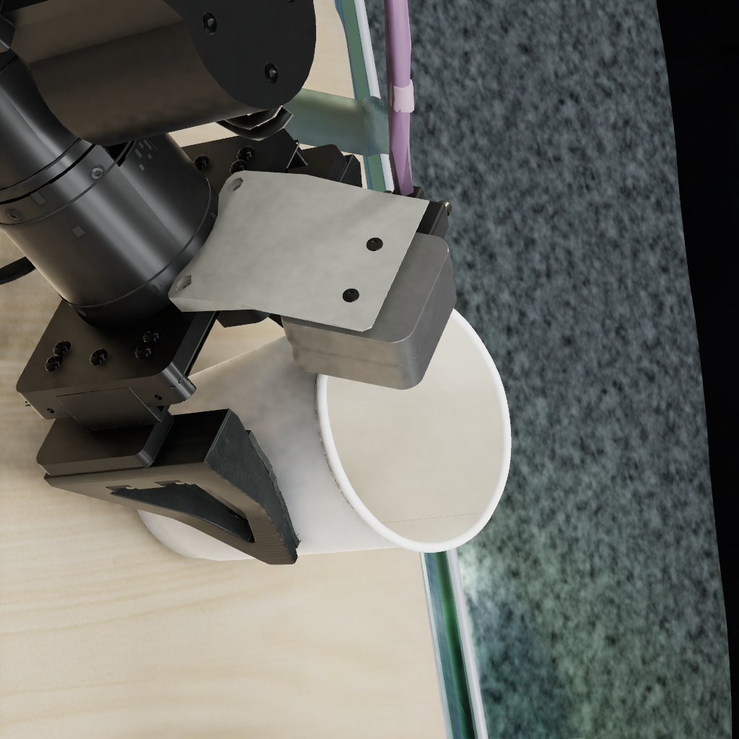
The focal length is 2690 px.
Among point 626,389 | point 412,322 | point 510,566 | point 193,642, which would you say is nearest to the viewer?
point 412,322

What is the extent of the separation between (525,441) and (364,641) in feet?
3.883

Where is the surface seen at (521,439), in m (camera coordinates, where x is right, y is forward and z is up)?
(0.121, 2.140, -0.055)

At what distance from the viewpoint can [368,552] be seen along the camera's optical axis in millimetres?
977

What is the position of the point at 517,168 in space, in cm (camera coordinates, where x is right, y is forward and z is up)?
(12.0, 219.6, 16.4)

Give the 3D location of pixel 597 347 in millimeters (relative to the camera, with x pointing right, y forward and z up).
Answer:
(188, 2227, 18)

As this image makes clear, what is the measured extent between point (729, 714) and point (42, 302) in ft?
4.809

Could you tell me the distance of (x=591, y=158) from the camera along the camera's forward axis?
226.7 cm

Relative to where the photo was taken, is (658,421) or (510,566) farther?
(658,421)

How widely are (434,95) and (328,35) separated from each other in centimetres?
113.4

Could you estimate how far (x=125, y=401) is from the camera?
0.801 metres

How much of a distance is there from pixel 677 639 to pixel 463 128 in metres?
0.460

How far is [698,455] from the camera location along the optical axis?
2297 millimetres

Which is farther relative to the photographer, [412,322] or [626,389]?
[626,389]

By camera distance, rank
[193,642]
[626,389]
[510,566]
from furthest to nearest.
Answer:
[626,389] → [510,566] → [193,642]

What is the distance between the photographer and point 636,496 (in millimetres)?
2229

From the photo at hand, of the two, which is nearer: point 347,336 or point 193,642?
point 347,336

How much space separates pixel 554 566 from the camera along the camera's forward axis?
214.1 cm

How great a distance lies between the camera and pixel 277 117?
2.428 ft

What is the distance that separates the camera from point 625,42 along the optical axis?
232.8cm

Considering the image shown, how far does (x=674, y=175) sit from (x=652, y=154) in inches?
1.26

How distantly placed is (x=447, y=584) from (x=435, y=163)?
341 millimetres

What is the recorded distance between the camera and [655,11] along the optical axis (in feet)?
7.766
